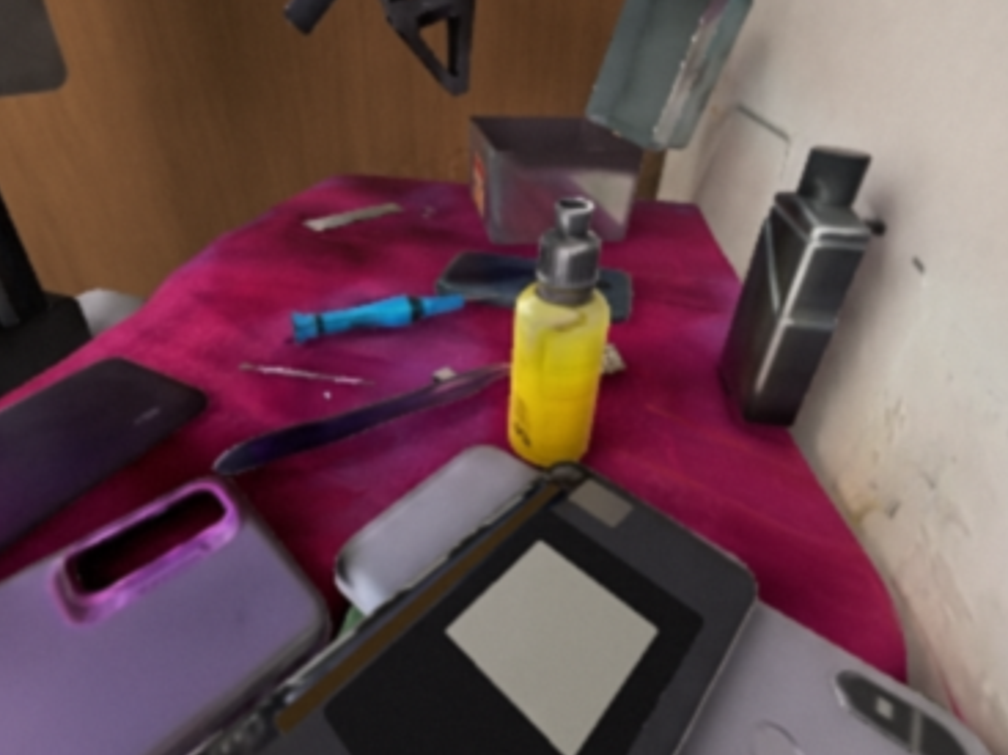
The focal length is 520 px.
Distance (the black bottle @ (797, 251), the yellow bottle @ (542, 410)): 0.12 metres
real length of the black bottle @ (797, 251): 0.10 metres
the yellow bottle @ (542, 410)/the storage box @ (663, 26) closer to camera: the yellow bottle
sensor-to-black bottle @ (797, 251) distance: 0.21 metres
